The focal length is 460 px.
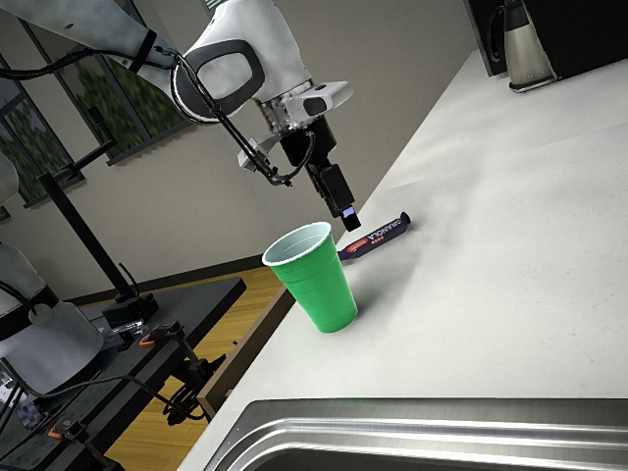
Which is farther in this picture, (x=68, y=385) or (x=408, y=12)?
(x=408, y=12)

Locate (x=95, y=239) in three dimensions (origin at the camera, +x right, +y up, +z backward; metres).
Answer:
(-0.432, -0.009, -0.910)

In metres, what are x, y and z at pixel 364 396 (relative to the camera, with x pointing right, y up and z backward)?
(0.049, -0.155, -0.443)

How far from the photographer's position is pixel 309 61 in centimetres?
240.2

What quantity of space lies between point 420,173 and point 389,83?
1.498 meters

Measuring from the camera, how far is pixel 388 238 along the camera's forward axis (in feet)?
2.355

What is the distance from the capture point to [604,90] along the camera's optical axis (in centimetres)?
87.2

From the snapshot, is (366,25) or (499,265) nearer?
(499,265)

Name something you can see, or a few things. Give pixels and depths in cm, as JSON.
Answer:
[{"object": "green cup", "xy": [306, 258], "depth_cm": 51.4}, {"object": "snack bar", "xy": [377, 240], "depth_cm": 71.6}]

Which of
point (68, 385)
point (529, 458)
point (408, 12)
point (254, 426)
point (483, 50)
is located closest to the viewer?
point (529, 458)

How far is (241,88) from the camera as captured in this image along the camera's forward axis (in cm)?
57.7

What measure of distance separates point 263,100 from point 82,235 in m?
0.504

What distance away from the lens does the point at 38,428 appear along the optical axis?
648 mm

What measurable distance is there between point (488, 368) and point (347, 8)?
2147 mm

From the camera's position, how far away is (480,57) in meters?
1.830

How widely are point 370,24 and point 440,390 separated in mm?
2113

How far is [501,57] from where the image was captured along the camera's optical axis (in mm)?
1299

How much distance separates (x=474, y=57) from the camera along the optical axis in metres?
1.895
